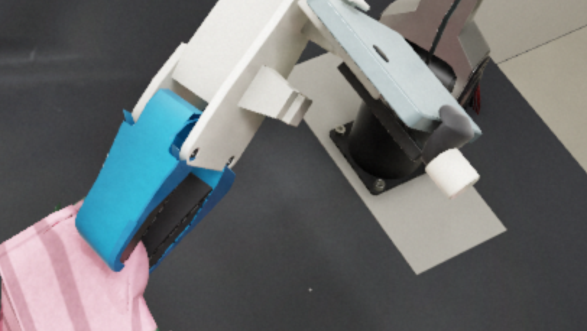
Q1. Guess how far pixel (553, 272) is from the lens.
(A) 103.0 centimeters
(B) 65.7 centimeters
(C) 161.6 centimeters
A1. A

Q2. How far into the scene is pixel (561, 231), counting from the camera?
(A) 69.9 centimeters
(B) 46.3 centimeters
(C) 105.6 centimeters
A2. C

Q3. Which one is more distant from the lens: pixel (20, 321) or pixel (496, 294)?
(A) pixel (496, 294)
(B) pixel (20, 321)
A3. A

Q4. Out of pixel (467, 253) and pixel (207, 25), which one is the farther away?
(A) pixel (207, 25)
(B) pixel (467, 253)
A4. B

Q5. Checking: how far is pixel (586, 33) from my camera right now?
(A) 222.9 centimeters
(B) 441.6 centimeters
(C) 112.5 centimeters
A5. A

